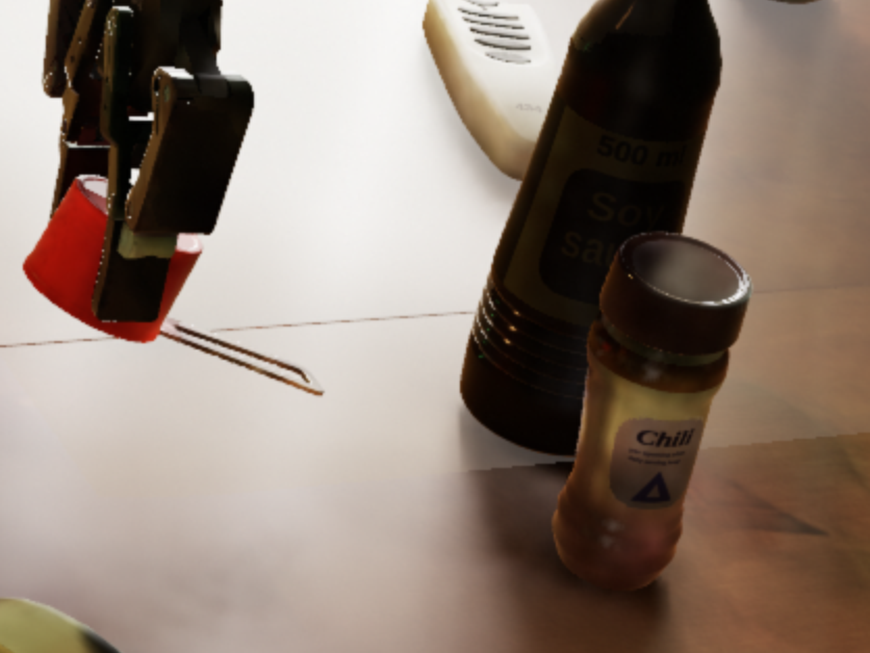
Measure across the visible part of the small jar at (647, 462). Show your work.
Real size ~ 4.1 cm
Endpoints: (576, 443), (690, 474)
Apparent size = sqrt((690 - 576)**2 + (474 - 443)**2) = 118 px
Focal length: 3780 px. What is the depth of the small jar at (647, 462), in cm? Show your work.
Distance from the camera = focal length * real size / apparent size = 3780 * 4.1 / 118 = 131.3 cm
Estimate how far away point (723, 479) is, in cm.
139.4
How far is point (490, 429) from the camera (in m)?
1.38
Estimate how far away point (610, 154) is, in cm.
131.9
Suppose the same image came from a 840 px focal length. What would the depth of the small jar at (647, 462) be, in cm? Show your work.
Distance from the camera = focal length * real size / apparent size = 840 * 4.1 / 118 = 29.2 cm
